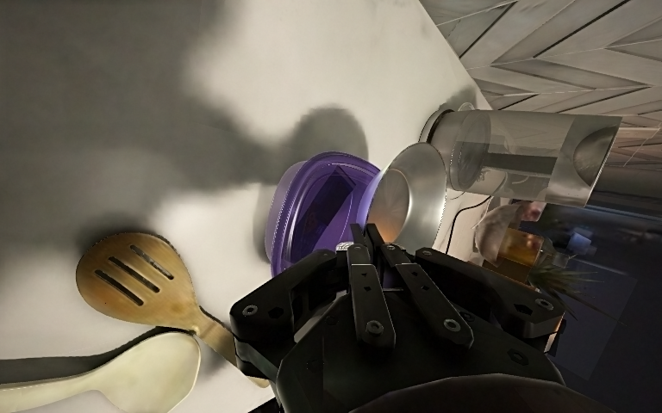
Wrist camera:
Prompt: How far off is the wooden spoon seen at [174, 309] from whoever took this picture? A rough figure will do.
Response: Its depth is about 8 in.

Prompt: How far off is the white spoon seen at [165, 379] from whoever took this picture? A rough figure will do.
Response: Its depth is about 9 in.

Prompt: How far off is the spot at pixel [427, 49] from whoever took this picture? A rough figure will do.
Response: Its depth is about 14 in.

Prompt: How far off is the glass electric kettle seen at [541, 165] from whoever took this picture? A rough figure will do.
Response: Its depth is about 12 in.

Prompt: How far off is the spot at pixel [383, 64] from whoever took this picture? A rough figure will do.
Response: Its depth is about 12 in.

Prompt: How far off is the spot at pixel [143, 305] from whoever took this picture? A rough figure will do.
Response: Its depth is about 8 in.

